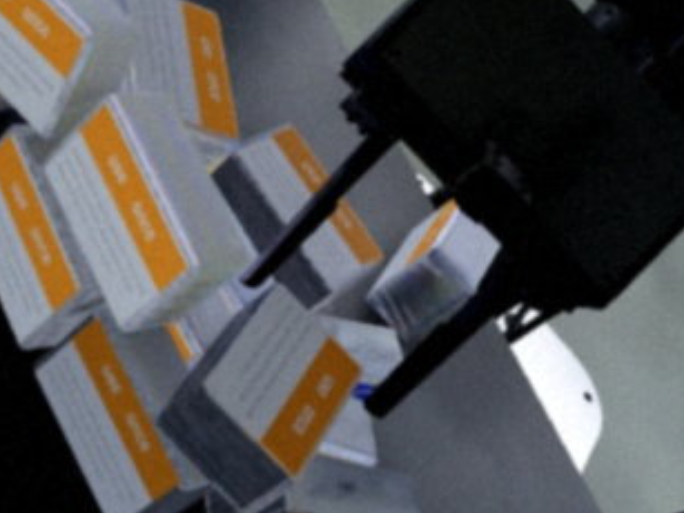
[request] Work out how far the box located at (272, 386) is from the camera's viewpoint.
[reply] The range from the camera to the box located at (272, 386) is 644mm.
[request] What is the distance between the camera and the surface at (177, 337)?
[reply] The z-distance from the camera to the surface at (177, 337) is 685mm.
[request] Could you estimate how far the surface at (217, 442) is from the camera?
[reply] The distance between the camera and the surface at (217, 442) comes out to 626mm.
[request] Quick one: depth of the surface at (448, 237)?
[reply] The camera sees the surface at (448, 237) at a depth of 861mm.
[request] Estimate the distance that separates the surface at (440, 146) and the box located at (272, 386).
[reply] Straight-line distance, the surface at (440, 146) to the box located at (272, 386): 130mm.
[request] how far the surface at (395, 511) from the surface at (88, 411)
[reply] A straight line from the surface at (395, 511) to the surface at (88, 411) would be 150mm long.
